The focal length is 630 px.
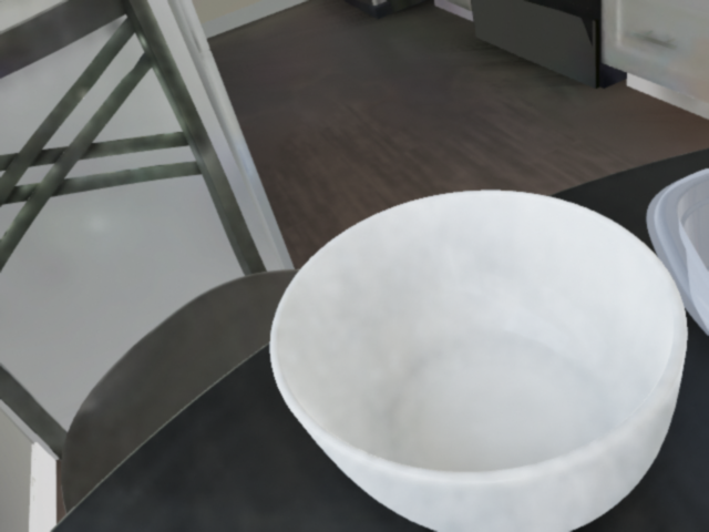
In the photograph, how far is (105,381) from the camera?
83.6 cm

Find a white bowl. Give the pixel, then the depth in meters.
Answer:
(386,358), 0.320 meters

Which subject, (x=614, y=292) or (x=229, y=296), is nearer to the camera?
(x=614, y=292)

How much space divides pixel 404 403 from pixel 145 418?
1.754ft

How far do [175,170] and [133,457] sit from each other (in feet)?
2.15

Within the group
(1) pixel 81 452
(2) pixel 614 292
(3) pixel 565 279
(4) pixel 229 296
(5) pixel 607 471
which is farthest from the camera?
(4) pixel 229 296

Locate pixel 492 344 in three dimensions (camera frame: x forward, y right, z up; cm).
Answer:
(32.3, 7.1, -4.0)

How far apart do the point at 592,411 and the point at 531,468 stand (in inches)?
4.11

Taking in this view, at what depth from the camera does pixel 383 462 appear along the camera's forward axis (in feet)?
0.67

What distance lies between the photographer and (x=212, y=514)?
0.976ft

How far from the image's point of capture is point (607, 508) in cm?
21.8

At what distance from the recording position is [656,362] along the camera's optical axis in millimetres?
250

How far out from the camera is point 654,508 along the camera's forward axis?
250 millimetres

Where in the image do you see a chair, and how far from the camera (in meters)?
[122,413], 0.771 meters

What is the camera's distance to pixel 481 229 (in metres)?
0.32

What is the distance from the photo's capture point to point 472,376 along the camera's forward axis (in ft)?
1.03

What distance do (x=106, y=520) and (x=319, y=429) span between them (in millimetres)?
157

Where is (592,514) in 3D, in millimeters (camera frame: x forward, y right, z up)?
(215, 81, -85)

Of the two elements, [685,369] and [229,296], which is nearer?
[685,369]
